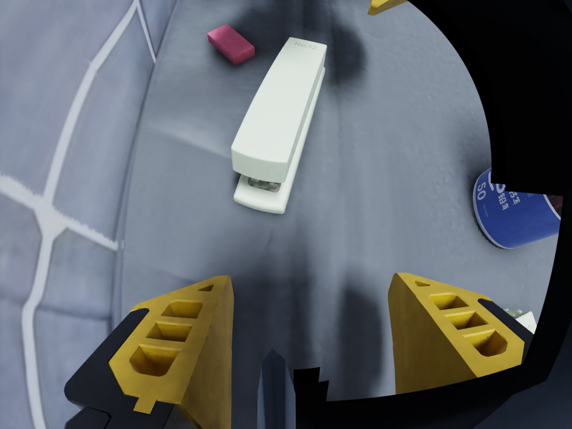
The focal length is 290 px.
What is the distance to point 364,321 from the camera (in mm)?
158

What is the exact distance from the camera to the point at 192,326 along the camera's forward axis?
0.069 meters

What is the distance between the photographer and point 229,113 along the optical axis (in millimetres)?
193

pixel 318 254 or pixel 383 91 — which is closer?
pixel 318 254

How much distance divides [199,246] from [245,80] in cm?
12.6

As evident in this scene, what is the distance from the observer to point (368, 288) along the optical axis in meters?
0.163

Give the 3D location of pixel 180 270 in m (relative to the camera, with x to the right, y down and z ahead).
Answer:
(-0.062, 0.033, 0.162)

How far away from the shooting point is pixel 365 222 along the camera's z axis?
0.175 meters

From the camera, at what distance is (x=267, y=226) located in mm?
171

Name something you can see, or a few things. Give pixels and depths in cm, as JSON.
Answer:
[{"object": "pink eraser", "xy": [223, 35], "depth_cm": 20.4}, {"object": "light green stapler", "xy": [273, 123], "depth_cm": 13.5}]

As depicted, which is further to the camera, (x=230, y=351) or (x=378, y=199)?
(x=378, y=199)

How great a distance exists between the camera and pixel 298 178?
7.12 inches

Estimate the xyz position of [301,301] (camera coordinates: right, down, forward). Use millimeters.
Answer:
(9, 49, 160)

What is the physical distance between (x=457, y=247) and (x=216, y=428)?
0.176 m

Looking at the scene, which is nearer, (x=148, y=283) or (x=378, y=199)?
(x=148, y=283)

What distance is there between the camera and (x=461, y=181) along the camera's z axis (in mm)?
186

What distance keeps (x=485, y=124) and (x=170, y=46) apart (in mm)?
282

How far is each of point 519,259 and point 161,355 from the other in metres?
0.235
